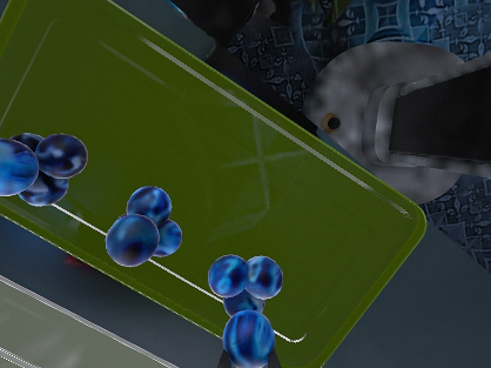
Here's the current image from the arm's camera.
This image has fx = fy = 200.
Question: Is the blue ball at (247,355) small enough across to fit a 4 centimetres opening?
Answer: Yes.

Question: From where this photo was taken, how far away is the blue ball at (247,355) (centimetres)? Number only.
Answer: 10

